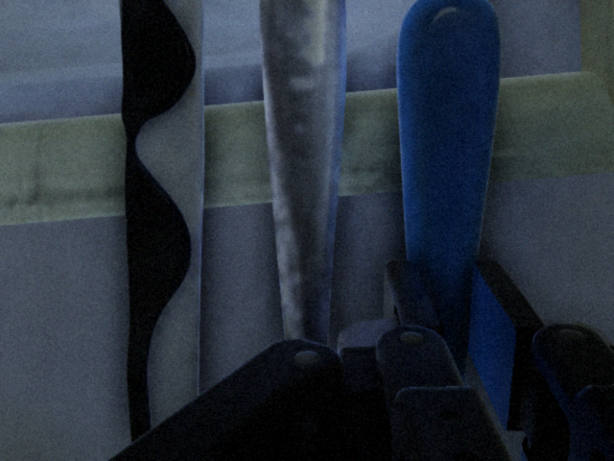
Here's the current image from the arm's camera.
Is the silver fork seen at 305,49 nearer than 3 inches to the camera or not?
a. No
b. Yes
a. No

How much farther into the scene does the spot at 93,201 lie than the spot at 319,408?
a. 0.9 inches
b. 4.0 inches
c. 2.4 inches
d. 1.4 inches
c. 2.4 inches

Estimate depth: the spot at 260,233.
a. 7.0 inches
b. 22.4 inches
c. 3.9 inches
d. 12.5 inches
a. 7.0 inches

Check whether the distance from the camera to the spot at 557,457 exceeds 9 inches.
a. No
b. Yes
a. No

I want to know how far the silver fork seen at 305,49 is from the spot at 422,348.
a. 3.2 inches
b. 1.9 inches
a. 3.2 inches

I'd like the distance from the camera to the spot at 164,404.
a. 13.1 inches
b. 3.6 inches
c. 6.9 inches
c. 6.9 inches

